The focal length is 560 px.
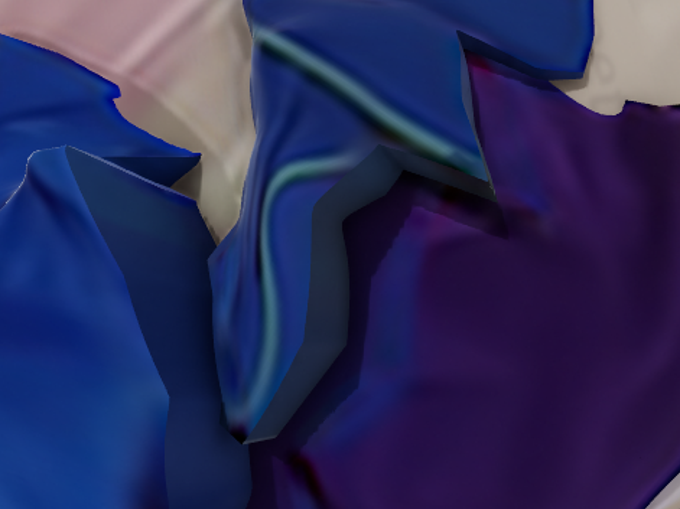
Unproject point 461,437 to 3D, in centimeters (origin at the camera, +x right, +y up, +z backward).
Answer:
(5.3, -8.0, -23.0)

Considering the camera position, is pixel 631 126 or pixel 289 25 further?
pixel 631 126

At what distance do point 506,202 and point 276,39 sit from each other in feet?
0.390

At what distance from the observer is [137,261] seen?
179mm

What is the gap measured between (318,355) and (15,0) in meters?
0.228

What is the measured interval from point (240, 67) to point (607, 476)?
0.921 ft

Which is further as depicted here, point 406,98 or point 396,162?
point 396,162

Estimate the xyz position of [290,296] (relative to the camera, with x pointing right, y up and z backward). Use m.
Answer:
(-0.016, -0.014, -0.187)

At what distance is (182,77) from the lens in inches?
9.55

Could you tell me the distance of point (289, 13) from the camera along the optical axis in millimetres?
219

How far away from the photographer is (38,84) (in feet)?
0.762

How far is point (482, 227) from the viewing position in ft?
0.768

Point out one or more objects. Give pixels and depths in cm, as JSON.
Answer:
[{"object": "crumpled dark blue cloth", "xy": [363, 82], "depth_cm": 20.0}, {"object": "crumpled purple cloth", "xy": [469, 426], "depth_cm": 23.0}]

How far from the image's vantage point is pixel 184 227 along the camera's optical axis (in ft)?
0.729

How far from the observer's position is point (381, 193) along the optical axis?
230 millimetres

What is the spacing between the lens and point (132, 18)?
0.236m

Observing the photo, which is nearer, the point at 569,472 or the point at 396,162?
the point at 396,162

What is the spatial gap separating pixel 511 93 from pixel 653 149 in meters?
0.081
